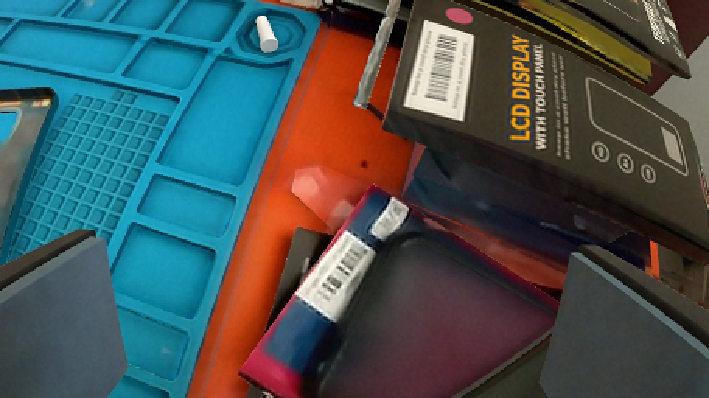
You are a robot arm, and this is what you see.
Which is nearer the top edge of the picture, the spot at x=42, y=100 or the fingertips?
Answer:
The spot at x=42, y=100
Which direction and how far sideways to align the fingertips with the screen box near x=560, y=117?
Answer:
0.088 metres to the right
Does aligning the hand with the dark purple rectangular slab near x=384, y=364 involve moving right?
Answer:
Yes
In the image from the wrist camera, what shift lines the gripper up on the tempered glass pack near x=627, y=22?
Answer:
0.139 metres to the right, 0.087 metres up
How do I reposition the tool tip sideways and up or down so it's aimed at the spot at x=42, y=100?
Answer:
0.161 metres to the left, 0.050 metres up
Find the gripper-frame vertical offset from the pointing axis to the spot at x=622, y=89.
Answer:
0.054 metres up
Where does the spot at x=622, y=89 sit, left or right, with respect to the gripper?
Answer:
Right
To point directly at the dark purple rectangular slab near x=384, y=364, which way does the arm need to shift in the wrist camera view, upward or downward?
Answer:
Down
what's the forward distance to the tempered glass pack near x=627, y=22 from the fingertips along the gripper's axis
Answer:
Roughly 0.110 metres
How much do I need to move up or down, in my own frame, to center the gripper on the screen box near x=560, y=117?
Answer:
0.037 metres up
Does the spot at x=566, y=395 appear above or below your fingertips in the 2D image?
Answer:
Below
